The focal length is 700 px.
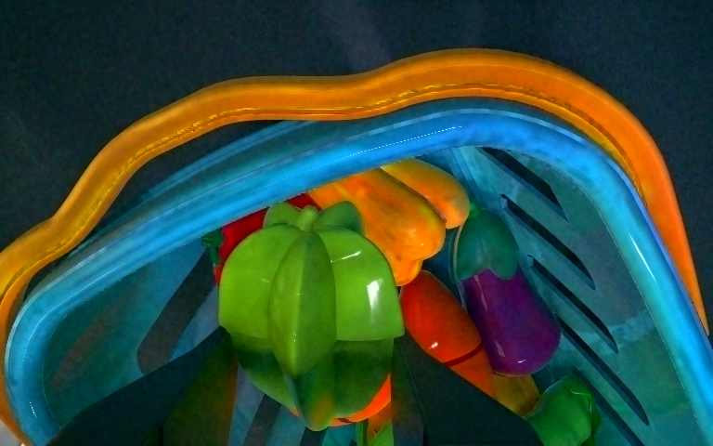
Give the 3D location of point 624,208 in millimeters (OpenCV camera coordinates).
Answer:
(61, -3, 159)

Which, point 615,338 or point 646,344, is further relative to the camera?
point 615,338

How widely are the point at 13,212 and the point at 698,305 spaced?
10.81 inches

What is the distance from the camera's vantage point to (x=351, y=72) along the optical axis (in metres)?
0.280

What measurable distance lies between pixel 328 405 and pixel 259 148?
3.05 inches

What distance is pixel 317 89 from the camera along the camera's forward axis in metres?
0.149

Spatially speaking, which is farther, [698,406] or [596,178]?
[698,406]

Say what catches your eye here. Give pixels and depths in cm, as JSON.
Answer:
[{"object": "green food", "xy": [276, 294], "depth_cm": 17.0}]

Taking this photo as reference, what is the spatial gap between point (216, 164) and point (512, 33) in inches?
5.70

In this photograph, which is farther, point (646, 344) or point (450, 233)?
point (450, 233)

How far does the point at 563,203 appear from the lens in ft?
0.653

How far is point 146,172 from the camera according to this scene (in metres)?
0.300

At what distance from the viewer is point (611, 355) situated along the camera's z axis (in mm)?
253

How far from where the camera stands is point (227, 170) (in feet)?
0.553

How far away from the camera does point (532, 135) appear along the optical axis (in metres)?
0.153

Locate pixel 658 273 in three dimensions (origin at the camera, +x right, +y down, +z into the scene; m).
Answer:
(0.072, 0.012, 0.166)

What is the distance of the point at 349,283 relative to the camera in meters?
0.175

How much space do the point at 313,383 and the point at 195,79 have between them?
0.150m
